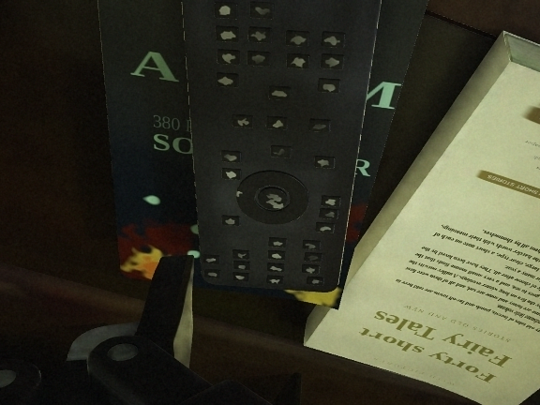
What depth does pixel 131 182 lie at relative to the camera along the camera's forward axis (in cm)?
27.9

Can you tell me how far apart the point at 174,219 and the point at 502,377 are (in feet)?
0.67

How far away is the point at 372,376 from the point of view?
0.41m

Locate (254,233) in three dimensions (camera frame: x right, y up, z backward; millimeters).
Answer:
(-6, -12, -259)

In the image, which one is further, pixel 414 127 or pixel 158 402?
pixel 414 127

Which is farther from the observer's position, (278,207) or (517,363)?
(517,363)

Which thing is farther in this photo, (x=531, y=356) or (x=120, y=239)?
(x=531, y=356)

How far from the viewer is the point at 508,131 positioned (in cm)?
25.4

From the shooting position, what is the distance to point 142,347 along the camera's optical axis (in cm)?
11.1

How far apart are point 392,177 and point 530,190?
0.06m

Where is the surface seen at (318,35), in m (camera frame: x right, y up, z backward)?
(0.014, 0.050, -0.197)

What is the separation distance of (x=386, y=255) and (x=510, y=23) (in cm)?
11.6

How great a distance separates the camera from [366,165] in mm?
263

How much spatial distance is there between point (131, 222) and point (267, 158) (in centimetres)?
9.2

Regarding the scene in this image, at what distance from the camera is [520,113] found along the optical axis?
248 mm

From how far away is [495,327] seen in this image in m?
0.34

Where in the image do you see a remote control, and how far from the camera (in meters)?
(283, 59), 0.204 meters

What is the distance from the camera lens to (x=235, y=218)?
25.3 cm
